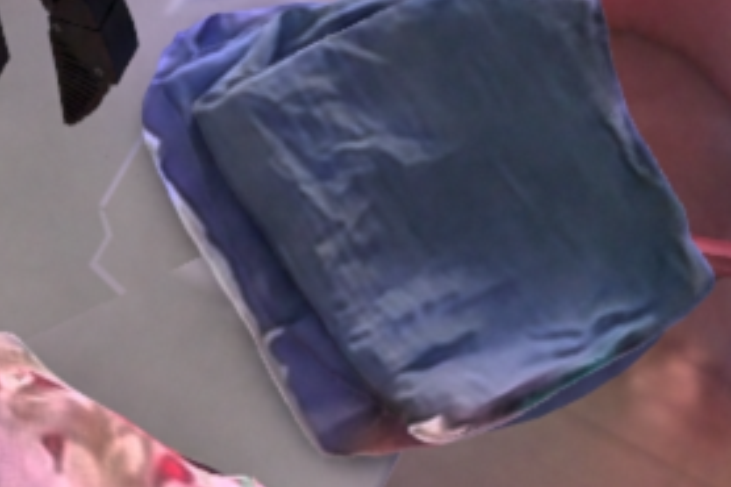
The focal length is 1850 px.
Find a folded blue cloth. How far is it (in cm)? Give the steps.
Position in the image: (493, 290)
Endpoints: (249, 283), (632, 121)
Apparent size = √((632 − 249)² + (283 − 121)²) = 416 px
Real size ≈ 21.8 cm
Depth = focal length × real size / apparent size = 1850 × 21.8 / 416 = 96.9 cm
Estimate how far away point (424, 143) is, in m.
0.96
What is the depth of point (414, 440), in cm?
96.1
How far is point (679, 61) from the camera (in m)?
1.88
